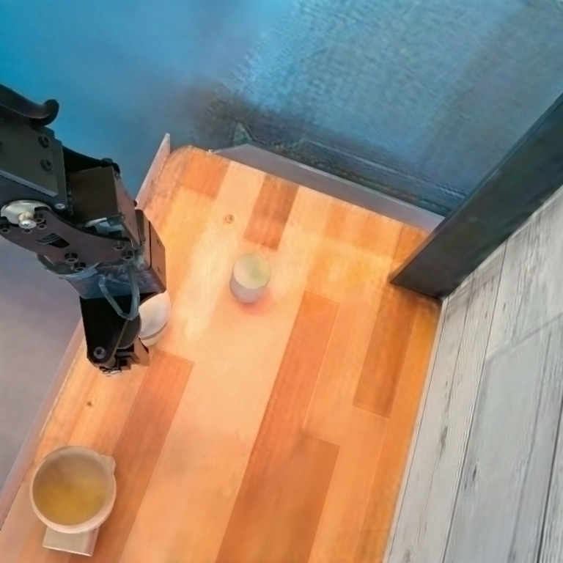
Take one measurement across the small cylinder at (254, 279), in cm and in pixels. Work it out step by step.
Physical size ≈ 2.8 cm
Endpoints: (231, 272), (268, 284)
Size in the image = √((268 - 231)² + (284 - 272)²) = 39 px
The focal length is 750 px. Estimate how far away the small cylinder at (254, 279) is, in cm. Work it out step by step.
Depth = focal length · physical size / size in the image = 750 · 2.8 / 39 = 53.8 cm
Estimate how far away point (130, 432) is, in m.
0.53
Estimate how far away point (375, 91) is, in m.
0.60
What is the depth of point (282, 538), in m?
0.51
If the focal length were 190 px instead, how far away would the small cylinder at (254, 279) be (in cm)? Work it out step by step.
Depth = focal length · physical size / size in the image = 190 · 2.8 / 39 = 13.6 cm
